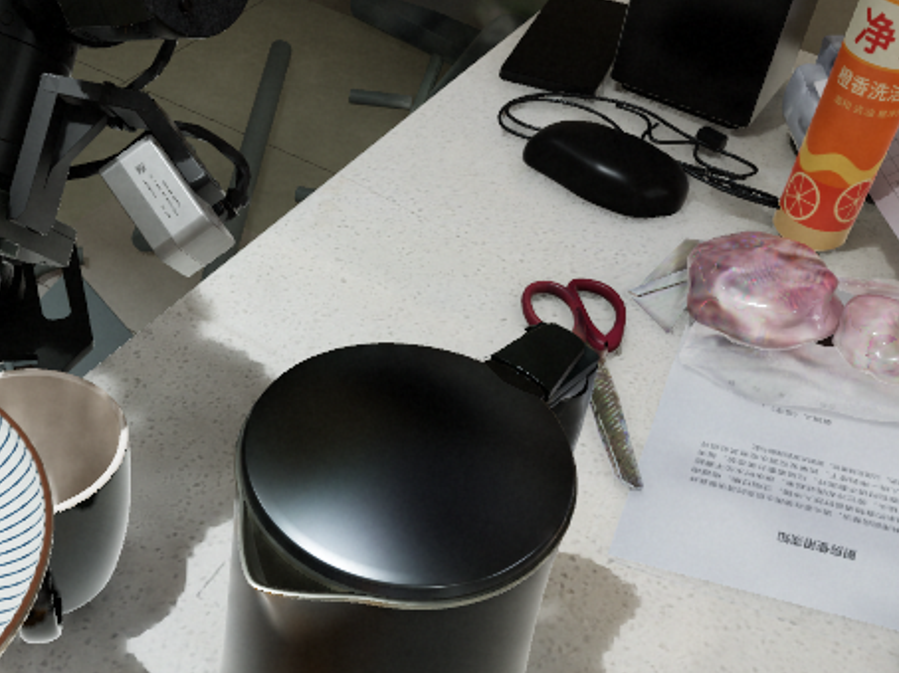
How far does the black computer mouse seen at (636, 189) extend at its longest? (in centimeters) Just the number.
11.7
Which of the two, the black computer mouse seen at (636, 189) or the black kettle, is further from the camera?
black computer mouse
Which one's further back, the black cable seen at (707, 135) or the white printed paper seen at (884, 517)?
black cable
